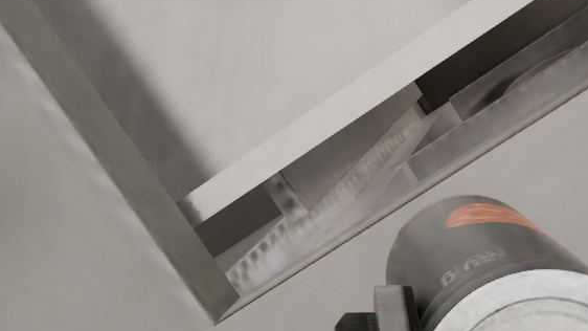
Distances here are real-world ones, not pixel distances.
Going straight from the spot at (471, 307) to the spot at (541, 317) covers 0.4in.
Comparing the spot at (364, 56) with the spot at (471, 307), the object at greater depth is the spot at (364, 56).
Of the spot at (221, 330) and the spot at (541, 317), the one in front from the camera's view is the spot at (541, 317).
